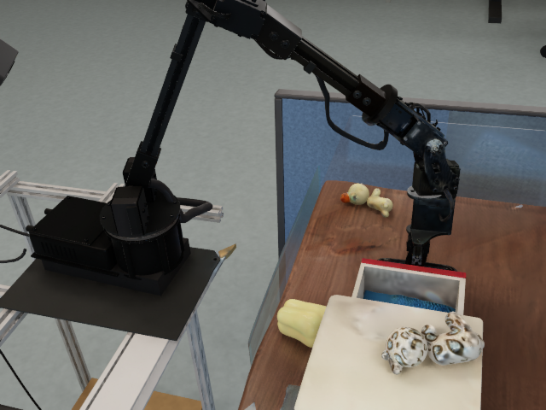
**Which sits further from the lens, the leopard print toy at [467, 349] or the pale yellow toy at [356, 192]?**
The pale yellow toy is further.

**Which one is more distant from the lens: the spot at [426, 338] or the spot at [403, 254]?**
It's the spot at [403, 254].

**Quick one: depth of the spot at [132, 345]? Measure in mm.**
715 mm.

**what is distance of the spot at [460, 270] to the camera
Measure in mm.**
798 mm from the camera.

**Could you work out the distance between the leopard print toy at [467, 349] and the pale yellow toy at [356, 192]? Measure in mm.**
408 mm or so.

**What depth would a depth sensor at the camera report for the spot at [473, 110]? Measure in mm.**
The camera is 988 mm from the spot at [473, 110].

